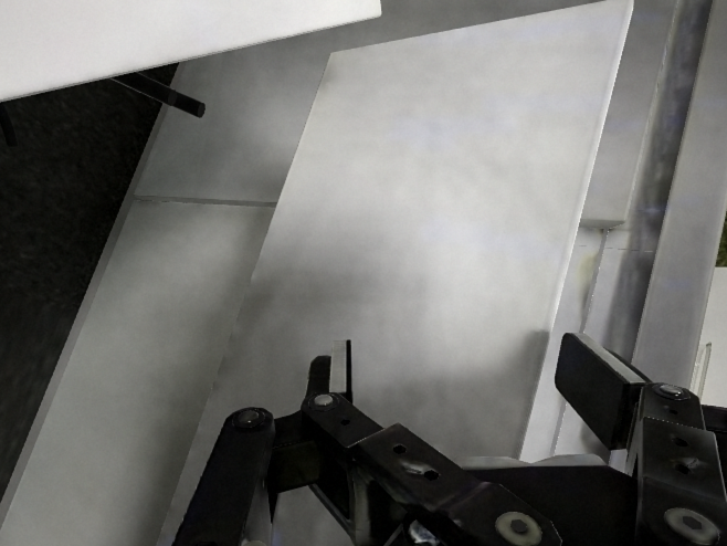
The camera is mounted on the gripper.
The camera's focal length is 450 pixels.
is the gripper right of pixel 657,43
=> no
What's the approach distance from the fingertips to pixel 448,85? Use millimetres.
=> Roughly 95 millimetres ahead of the tips.
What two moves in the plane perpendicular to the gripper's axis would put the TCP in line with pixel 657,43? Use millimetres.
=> The gripper should go 232 millimetres to the right and 151 millimetres up.
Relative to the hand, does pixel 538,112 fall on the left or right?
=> Hmm, right.
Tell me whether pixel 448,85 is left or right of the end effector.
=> The answer is right.
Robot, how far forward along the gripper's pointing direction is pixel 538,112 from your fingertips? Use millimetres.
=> Roughly 60 millimetres.
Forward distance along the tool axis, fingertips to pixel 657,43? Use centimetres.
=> Around 29.2 centimetres to go.
